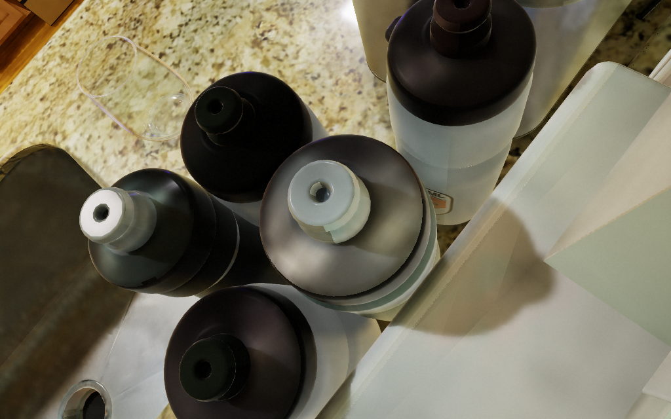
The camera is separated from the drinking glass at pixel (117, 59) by forty-three centimetres.
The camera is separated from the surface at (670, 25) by twenty-eight centimetres.
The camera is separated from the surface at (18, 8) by one hundred eighty-one centimetres.
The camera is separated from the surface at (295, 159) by sixteen centimetres.
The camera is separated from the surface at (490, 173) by twenty-six centimetres.
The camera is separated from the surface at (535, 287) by sixteen centimetres.
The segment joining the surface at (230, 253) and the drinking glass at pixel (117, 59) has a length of thirty-one centimetres.
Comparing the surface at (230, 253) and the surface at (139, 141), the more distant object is the surface at (139, 141).
